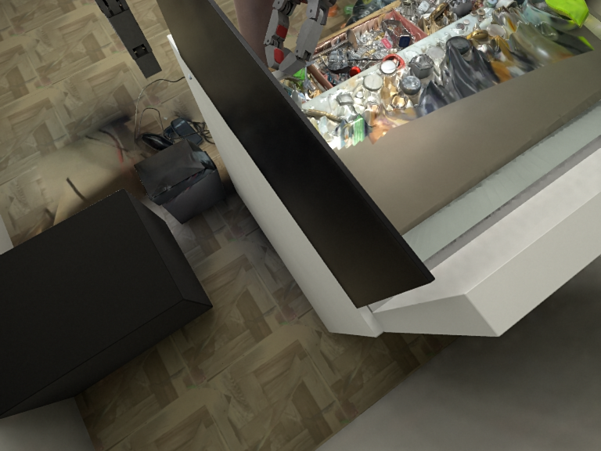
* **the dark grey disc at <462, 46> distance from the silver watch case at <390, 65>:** 6.1 inches
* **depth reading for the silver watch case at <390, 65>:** 28.2 inches
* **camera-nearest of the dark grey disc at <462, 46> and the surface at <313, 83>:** the dark grey disc at <462, 46>
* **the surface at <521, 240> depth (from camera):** 11.5 inches
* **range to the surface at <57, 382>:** 40.3 inches
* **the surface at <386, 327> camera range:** 20.7 inches
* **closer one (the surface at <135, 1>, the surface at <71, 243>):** the surface at <71, 243>
